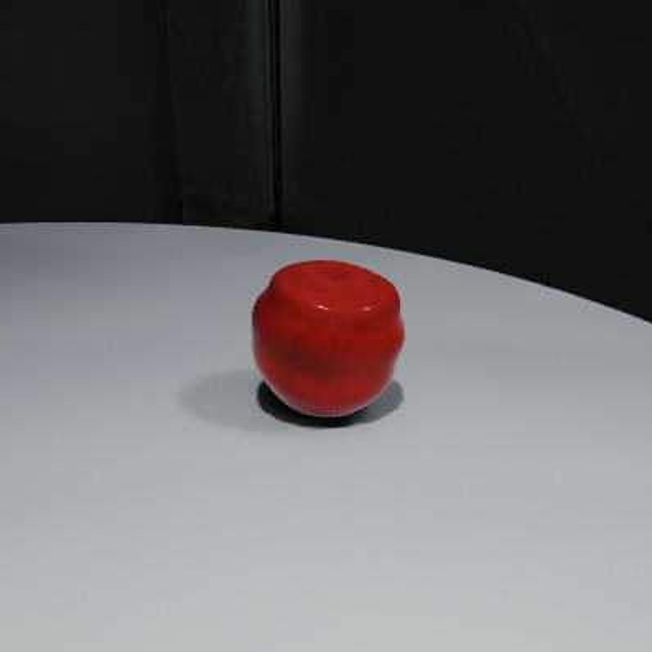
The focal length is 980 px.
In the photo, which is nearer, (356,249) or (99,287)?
(99,287)

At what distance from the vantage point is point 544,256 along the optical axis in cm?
102.6

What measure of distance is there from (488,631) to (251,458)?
15.5 cm

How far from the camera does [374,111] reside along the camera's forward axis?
92.0 centimetres

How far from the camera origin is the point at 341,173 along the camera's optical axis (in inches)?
36.70

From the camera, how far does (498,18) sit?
3.030 ft

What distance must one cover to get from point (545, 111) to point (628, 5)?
0.122 metres

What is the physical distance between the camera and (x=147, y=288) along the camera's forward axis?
684 mm

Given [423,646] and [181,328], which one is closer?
[423,646]

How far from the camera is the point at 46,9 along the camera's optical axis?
859 millimetres

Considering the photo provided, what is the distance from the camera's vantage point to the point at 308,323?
0.456 m

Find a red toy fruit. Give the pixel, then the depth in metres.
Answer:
[326, 328], 0.455 metres

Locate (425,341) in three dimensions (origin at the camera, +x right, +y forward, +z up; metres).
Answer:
(0.060, 0.588, -0.010)

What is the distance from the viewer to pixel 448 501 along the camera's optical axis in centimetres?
41.7

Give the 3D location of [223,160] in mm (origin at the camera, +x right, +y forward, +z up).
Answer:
(-97, 921, 154)

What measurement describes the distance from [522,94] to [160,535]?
692 mm

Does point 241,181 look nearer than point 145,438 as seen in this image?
No

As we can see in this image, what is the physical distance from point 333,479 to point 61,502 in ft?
0.391
